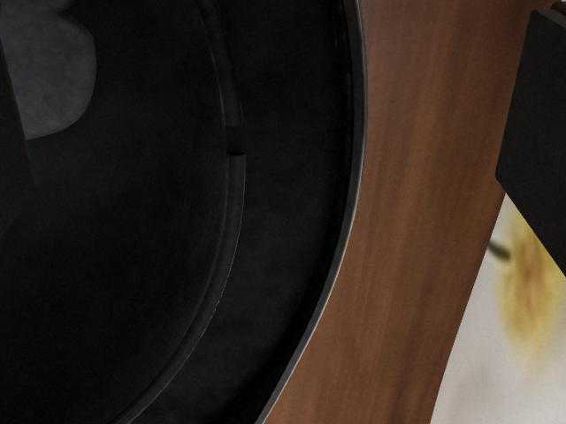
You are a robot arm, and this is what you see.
Q: Which is the more distant of the spot at pixel (156,415) and the spot at pixel (479,208)?
A: spot at pixel (479,208)
Q: Given 3 in, is the spot at pixel (218,215) nearer the camera than that? Yes or no?
A: No.
Q: What distance separates the spot at pixel (311,107) from the camera in inches? Just the number.
A: 3.6
Q: In the actual world, the spot at pixel (311,107) is how far from the spot at pixel (218,215) in inches? Just the number.
A: 2.0
